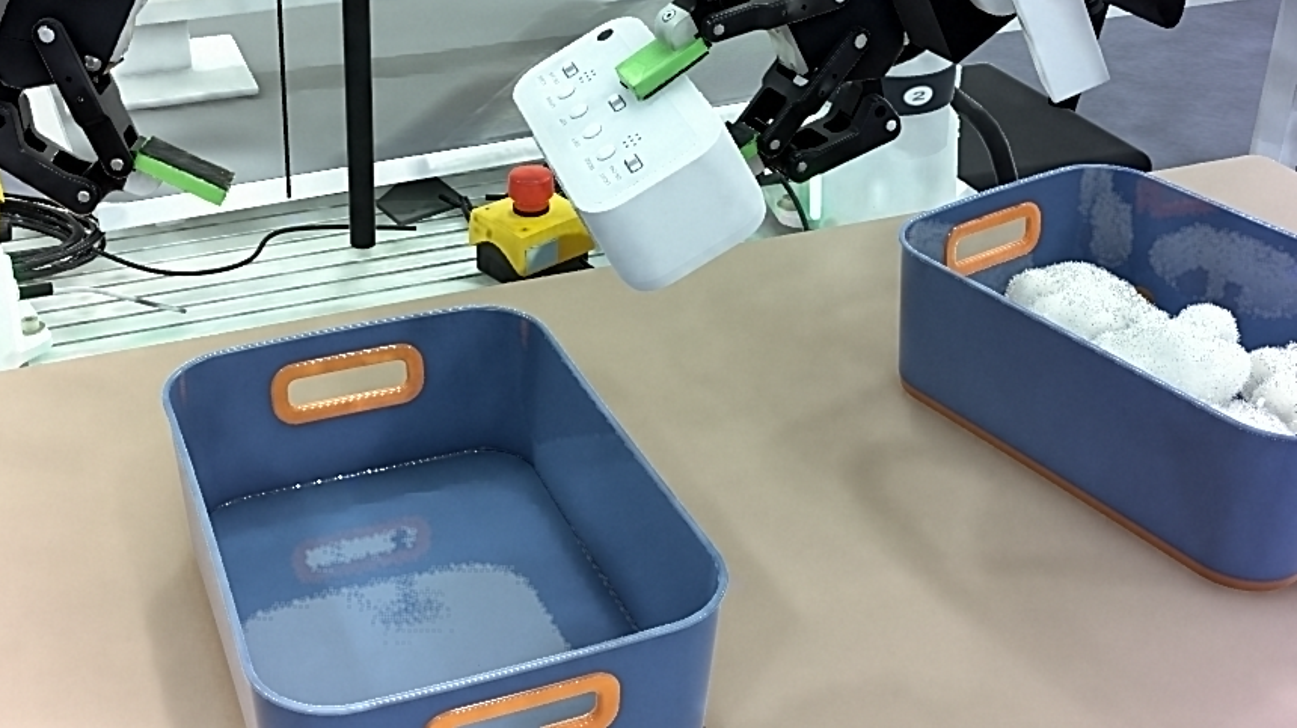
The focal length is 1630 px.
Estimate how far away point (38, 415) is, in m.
0.957
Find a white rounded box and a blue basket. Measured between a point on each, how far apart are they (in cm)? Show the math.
White rounded box: pixel (659, 205), depth: about 64.0 cm
Blue basket: pixel (501, 611), depth: about 77.4 cm
Offset across the image: about 20.0 cm
Depth offset = 77.4 - 64.0 = 13.4 cm
Total distance = sqrt(offset across the image^2 + depth offset^2) = sqrt(20.0^2 + 13.4^2) = 24.1 cm
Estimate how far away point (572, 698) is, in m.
0.722
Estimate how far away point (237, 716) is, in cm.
73.2
